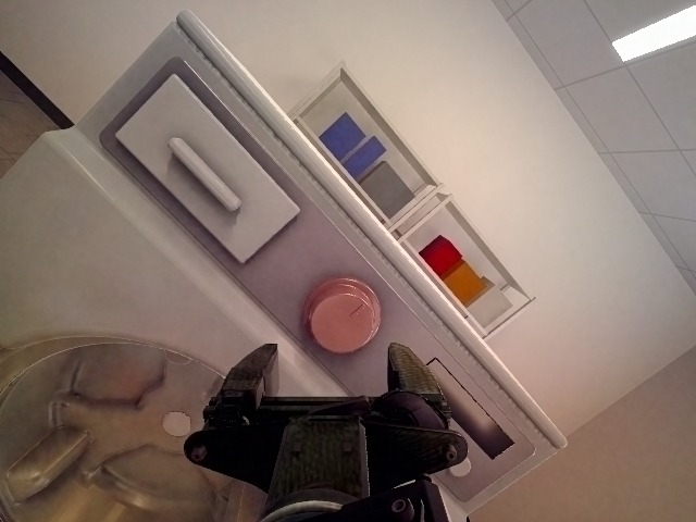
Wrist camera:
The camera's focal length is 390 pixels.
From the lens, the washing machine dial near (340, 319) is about 23.2 cm away.
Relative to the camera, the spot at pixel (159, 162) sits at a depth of 22.2 cm.
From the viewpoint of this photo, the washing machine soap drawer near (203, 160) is 22.3 cm away.
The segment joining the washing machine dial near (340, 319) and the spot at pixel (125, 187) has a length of 14.7 cm.
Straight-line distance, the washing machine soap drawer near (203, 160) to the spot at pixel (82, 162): 6.5 cm.
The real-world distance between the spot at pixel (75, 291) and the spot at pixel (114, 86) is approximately 12.0 cm.
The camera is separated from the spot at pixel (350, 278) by 24.0 cm.
